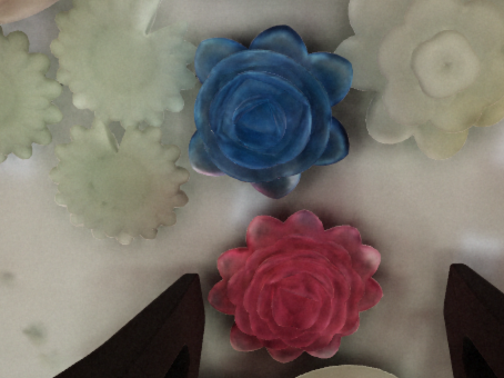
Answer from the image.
how far away is the pale green wax flower seen at (107, 35) from the camera in this shot
(in inches) No need to be exact. Answer in JSON. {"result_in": 4}
Robot, is the white wax rosette seen at (419, 73) under 1 inch from your finger tips? Answer in JSON. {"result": false}
Gripper pointing at the pale green wax flower seen at (107, 35) with under 1.3 inches of offset from its axis? Answer in JSON. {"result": false}
Does pixel (53, 222) appear on the left or right relative to the tool tip? Answer in JSON. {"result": "left"}
Left or right: which way must the jaws travel to line up with pixel (19, 87)? Answer in JSON. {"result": "left"}
So how far away from us is pixel (53, 222) in this picture? (in inches) No need to be exact. Answer in JSON. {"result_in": 5}
